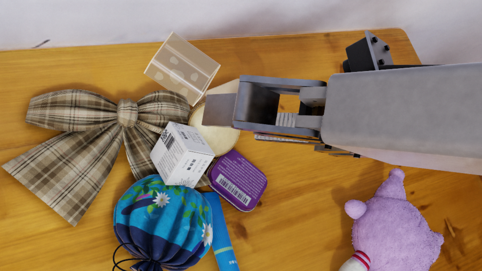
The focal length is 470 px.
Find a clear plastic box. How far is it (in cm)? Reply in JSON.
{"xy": [171, 67], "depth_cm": 44.5}
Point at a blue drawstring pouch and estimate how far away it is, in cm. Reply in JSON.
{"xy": [180, 218], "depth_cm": 38.4}
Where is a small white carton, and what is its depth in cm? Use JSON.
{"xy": [172, 159], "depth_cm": 39.3}
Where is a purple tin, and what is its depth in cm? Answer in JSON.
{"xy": [241, 172], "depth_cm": 45.2}
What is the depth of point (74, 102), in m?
0.393
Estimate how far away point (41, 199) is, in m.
0.369
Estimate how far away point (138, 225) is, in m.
0.364
